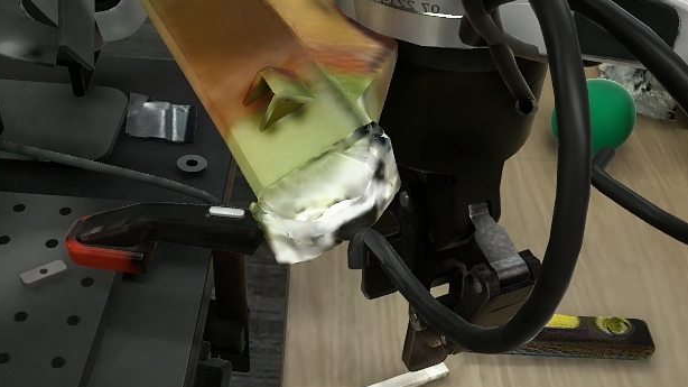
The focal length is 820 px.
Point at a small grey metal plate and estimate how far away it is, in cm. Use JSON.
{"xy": [34, 276], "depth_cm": 40.1}
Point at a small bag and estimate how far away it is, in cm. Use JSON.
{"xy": [183, 125], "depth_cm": 51.8}
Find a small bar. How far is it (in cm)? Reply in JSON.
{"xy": [412, 381], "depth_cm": 44.5}
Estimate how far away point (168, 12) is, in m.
0.278
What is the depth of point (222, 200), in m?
0.474
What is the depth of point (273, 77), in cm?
22.8
